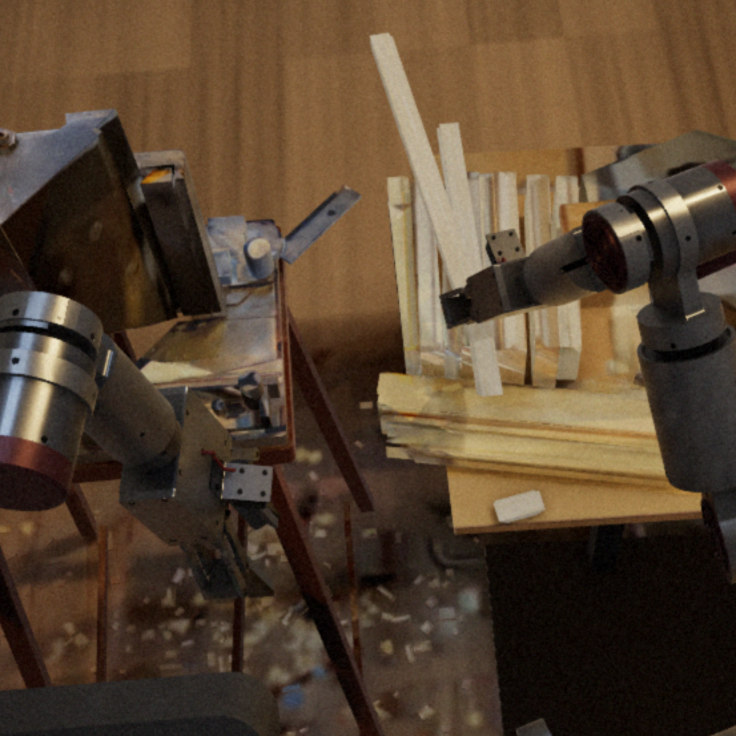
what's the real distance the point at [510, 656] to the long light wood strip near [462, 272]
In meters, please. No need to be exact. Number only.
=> 1.0
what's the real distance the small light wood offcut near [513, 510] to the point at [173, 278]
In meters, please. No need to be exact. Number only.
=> 0.4
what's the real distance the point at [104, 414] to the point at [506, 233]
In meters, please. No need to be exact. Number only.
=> 0.5
